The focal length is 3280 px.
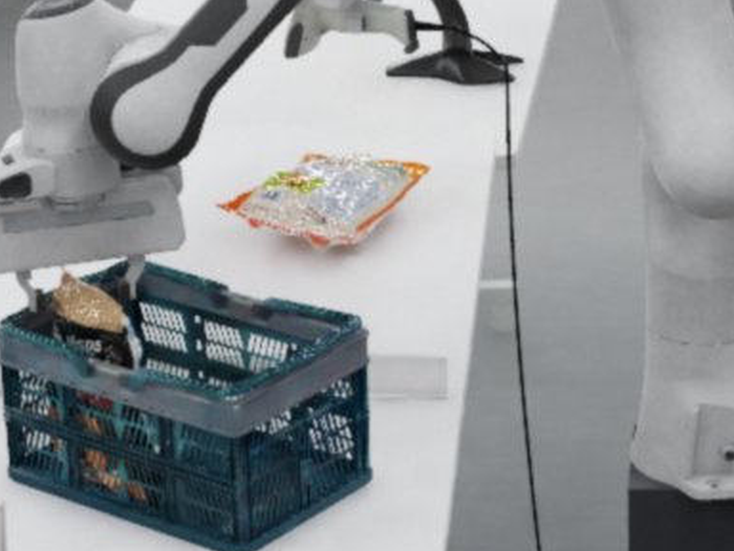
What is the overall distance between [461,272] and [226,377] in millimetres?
469

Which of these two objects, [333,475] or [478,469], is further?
[478,469]

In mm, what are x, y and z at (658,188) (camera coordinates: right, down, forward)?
(271, -81, 3058)

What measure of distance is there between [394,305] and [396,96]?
0.779m

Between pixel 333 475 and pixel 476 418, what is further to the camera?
pixel 476 418

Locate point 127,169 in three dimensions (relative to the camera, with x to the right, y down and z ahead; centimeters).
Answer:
(-22.3, -9.9, 305.5)

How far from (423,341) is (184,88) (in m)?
0.622

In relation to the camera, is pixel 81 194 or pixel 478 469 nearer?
pixel 81 194

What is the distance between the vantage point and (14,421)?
312.4 centimetres

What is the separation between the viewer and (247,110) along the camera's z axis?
4.220m

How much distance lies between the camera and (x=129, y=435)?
3.034 metres

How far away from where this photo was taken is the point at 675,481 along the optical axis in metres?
3.088

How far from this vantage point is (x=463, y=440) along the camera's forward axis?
493.4 centimetres

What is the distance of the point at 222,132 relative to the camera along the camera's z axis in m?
4.017

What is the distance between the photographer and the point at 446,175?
12.654 feet

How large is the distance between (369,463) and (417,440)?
0.328 ft

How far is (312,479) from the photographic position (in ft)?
10.245
